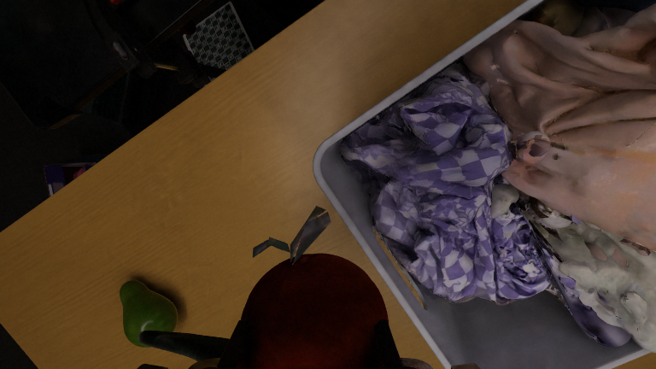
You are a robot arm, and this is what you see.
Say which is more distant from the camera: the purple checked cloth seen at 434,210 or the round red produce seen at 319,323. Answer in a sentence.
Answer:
From the camera's viewpoint, the farther of the purple checked cloth seen at 434,210 and the round red produce seen at 319,323 is the purple checked cloth.
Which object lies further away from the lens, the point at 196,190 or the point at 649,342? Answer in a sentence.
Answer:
Comparing the point at 196,190 with the point at 649,342, the object at greater depth is the point at 196,190.
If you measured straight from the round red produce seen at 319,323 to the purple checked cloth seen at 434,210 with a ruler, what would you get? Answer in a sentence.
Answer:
As the crow flies, the round red produce seen at 319,323 to the purple checked cloth seen at 434,210 is 190 mm.
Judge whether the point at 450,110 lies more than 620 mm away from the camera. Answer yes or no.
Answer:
no
